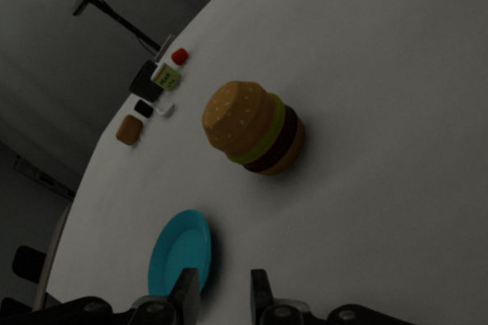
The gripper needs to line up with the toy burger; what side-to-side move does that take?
Close to 1.6 centimetres to the right.

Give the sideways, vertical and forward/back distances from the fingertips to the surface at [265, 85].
The fingertips need to go 3.3 centimetres to the right, 13.3 centimetres up and 13.5 centimetres forward.

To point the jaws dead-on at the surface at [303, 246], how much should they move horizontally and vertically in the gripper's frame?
Aligning the claw with the surface at [303, 246] in the tool frame takes 4.3 centimetres to the right and 1.1 centimetres up.

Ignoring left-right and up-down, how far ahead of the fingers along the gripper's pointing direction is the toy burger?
Approx. 3.5 centimetres.

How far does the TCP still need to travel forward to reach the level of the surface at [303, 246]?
It's 2.6 centimetres.

